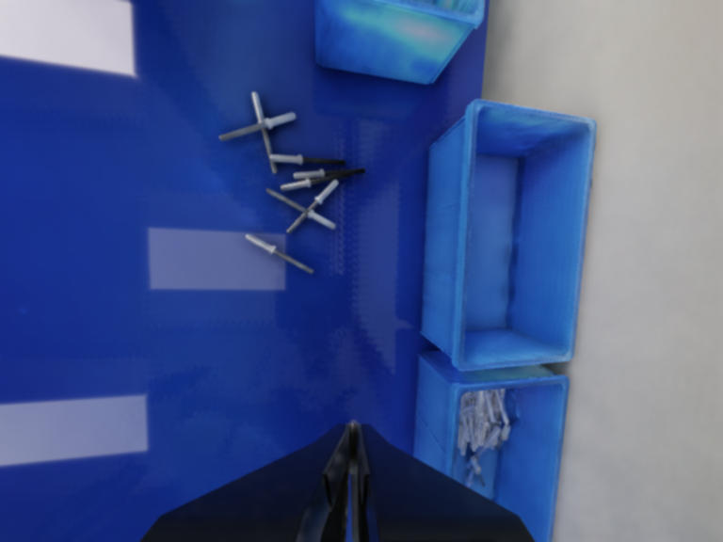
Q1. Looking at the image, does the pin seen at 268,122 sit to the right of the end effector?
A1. Nope

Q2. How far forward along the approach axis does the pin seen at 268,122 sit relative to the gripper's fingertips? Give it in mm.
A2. 37 millimetres

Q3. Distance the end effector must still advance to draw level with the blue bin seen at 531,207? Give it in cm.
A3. 6.9 centimetres

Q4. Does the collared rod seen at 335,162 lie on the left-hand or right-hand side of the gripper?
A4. Left

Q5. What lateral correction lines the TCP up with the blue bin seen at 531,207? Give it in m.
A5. 0.127 metres right

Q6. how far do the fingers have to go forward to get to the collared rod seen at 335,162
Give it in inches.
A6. 2.0 inches

